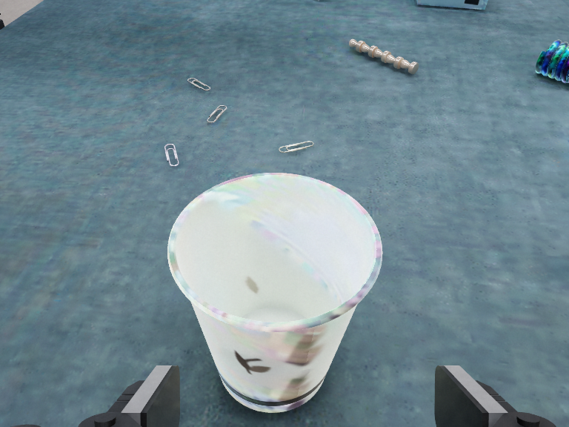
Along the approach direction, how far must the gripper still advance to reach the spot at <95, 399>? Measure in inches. 2.0
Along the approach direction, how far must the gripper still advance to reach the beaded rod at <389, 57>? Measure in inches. 12.3
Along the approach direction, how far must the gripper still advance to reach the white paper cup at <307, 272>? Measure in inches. 2.5
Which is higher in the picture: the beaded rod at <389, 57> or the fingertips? the beaded rod at <389, 57>
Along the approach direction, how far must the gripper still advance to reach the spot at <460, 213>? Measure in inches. 6.1
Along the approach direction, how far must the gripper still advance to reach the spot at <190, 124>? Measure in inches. 9.0
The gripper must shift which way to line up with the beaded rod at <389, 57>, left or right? right
